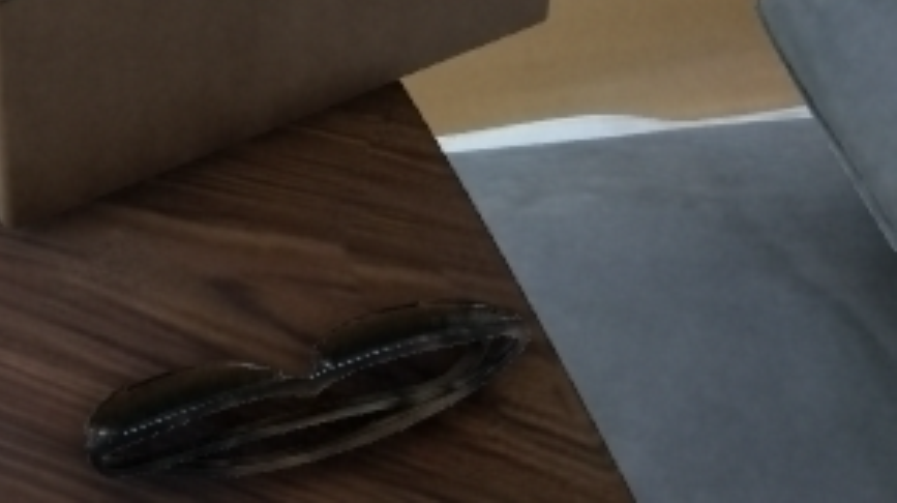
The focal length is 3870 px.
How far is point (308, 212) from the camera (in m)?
1.212
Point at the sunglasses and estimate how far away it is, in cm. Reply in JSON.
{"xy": [342, 355], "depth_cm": 114.0}
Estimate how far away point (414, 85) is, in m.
2.522
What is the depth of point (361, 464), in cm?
114.3
